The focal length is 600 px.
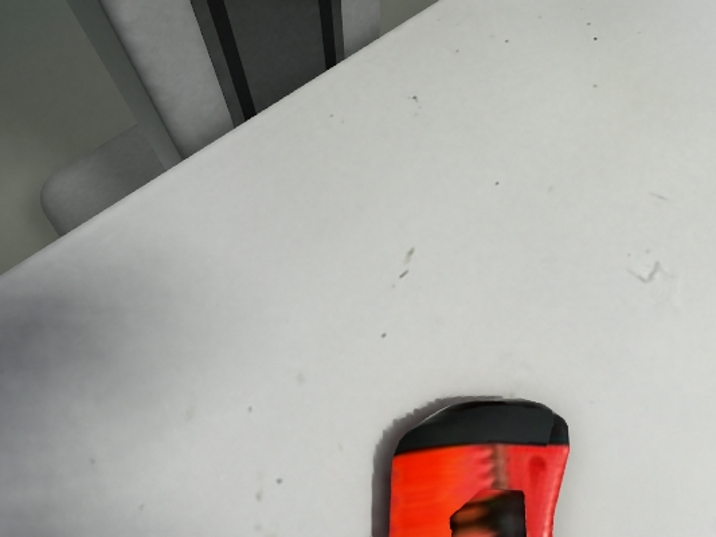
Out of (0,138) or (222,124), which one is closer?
(222,124)

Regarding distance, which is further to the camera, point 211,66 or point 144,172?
point 144,172

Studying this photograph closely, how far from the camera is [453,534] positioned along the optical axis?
198 mm

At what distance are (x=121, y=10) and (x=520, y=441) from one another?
0.293 meters

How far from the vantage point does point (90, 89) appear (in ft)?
4.085

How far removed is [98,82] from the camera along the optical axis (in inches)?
49.28

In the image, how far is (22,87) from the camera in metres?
1.251

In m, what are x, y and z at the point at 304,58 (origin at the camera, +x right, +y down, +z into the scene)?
(-0.039, -0.154, 0.438)

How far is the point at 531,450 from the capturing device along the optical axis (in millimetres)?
211

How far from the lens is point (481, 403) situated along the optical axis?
21.9cm

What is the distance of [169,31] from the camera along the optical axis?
34.8cm

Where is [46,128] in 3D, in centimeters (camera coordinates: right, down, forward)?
(-62.8, -28.3, 120.8)

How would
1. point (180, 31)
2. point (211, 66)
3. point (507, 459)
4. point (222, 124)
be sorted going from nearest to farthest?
point (507, 459) → point (180, 31) → point (211, 66) → point (222, 124)

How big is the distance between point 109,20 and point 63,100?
1.041 metres

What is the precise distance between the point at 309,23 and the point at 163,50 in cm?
10.9

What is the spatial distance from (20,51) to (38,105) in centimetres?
16.0

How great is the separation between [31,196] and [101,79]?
29.4 centimetres

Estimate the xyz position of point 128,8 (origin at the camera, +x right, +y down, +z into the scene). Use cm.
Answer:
(-12.3, -13.9, 32.1)

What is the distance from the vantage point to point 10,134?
120.3 cm

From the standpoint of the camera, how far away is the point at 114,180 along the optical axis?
31.18 inches

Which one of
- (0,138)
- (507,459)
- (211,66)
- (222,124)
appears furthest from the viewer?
(0,138)

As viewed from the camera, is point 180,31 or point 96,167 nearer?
point 180,31
